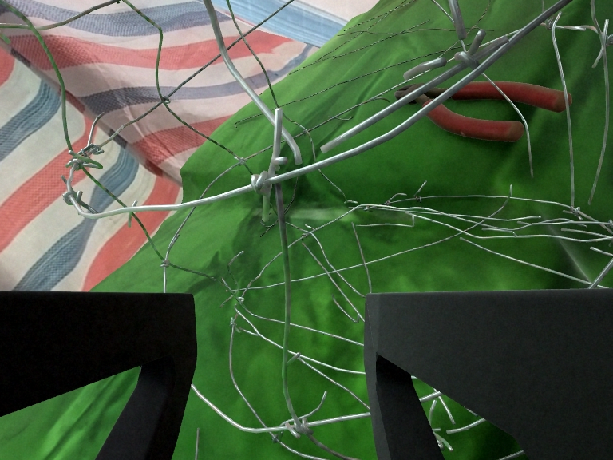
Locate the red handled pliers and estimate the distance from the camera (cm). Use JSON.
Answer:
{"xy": [479, 126], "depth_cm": 31.2}

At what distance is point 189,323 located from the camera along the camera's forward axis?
0.273 feet

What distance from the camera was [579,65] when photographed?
377 millimetres

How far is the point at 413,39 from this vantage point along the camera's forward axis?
55.6cm

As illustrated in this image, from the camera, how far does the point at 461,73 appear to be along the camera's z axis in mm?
417

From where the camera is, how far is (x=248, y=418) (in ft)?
0.79

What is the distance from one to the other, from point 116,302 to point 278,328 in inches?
9.78

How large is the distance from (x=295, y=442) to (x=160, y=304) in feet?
0.57

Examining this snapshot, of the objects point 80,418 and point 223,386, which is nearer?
point 223,386

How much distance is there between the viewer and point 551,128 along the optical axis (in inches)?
13.42

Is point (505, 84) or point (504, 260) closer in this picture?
point (504, 260)

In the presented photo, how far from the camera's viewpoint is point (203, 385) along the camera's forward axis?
0.28 metres

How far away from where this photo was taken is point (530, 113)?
33.3 centimetres

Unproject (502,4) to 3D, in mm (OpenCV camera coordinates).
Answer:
(219, -253, 499)

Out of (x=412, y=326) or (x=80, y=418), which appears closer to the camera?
(x=412, y=326)

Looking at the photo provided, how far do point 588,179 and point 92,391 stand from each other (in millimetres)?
413

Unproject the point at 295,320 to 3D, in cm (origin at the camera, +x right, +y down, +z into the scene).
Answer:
(-0.7, 6.0, 29.5)

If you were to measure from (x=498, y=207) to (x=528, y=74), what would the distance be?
13.1cm
